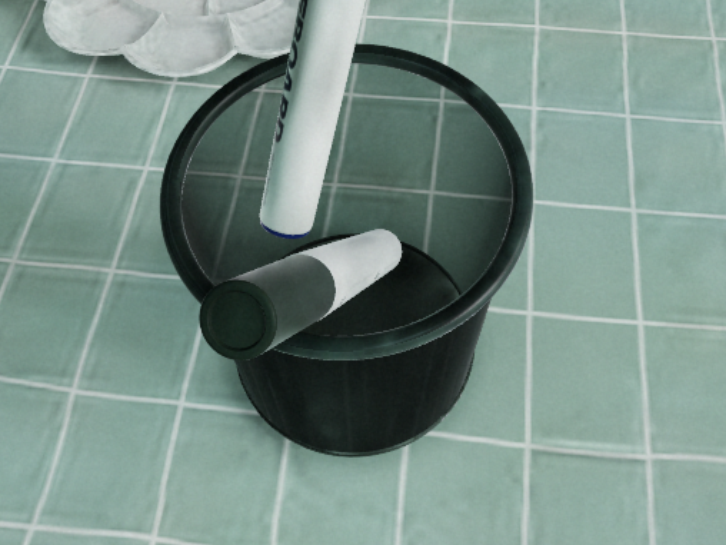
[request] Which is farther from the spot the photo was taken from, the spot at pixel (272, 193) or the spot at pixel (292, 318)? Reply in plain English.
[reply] The more distant is the spot at pixel (272, 193).
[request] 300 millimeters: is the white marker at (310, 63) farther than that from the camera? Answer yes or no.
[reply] no
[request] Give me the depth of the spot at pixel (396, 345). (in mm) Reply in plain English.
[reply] The depth is 152 millimeters.
